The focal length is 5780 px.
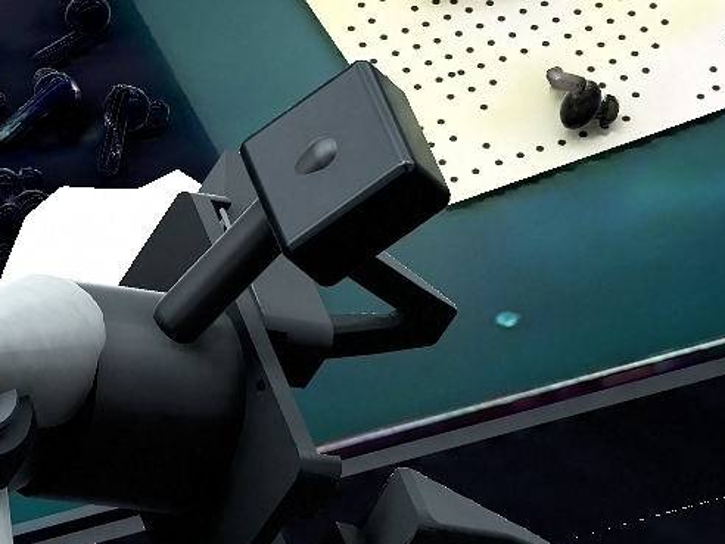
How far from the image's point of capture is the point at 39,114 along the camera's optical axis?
188.2cm

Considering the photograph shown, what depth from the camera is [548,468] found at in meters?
2.76

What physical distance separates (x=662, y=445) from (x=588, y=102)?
90.3 centimetres

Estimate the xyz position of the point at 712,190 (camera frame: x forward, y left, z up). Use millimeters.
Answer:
(1878, -114, 26)

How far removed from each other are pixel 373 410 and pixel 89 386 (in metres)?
0.36

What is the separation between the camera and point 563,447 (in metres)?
2.77

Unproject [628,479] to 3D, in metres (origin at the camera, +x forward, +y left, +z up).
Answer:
(2.754, -0.126, -0.099)

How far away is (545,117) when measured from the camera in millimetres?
1896

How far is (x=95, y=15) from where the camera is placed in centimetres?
190.8

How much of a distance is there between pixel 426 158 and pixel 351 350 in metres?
0.15

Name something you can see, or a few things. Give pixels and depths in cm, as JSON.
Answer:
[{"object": "earbud", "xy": [86, 12], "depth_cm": 190.7}]

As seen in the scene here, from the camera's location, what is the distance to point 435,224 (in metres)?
1.87

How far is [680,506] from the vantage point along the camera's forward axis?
2.74 metres

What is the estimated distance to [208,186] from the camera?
154.8 centimetres
